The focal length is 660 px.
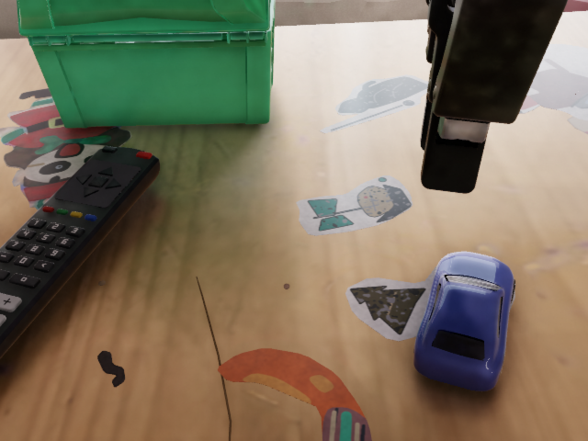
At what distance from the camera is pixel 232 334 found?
27.2 centimetres

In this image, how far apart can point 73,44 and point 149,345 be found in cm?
19.2

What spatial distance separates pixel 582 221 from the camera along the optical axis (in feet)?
1.060

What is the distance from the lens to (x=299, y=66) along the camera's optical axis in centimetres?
47.6

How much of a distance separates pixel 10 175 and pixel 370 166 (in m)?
0.202

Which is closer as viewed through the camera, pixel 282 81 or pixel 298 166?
pixel 298 166

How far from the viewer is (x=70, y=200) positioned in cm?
32.3

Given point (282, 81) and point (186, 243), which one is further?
point (282, 81)

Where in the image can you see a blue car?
[480,303]

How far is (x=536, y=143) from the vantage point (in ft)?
1.252

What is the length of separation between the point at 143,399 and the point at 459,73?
0.161 m

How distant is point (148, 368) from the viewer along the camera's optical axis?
0.260 meters

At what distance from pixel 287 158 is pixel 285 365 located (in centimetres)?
15.1

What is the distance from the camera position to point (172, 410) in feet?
0.800

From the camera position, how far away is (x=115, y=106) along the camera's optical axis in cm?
40.3

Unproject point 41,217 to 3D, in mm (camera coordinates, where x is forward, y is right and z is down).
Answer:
(314, -119, -2)

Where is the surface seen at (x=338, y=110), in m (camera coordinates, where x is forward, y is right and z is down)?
(0.421, 0.028, -0.070)

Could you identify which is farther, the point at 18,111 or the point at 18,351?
the point at 18,111

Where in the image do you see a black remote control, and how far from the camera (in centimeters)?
[103,183], 33.1 centimeters
